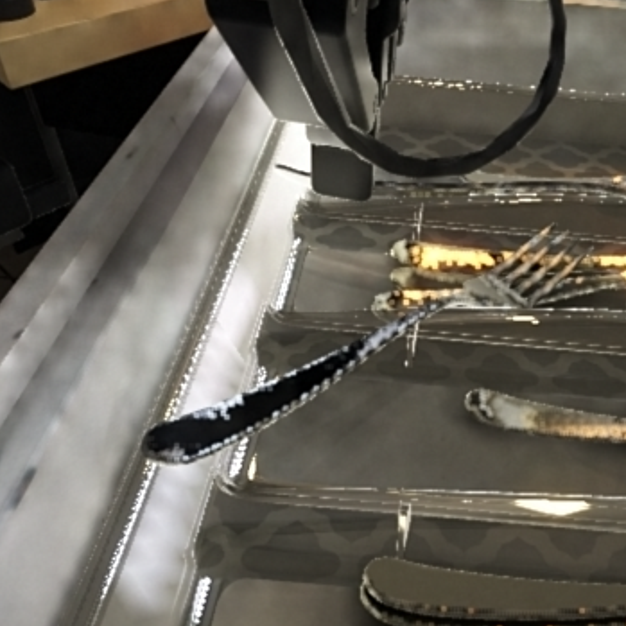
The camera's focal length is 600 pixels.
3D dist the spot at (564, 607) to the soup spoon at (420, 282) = 12.1 cm
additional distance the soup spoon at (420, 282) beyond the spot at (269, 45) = 12.2 cm
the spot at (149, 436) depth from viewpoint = 14.8 cm
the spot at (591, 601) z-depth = 15.3 cm
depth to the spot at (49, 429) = 11.8 cm
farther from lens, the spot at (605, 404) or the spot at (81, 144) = the spot at (81, 144)
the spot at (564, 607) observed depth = 15.3 cm
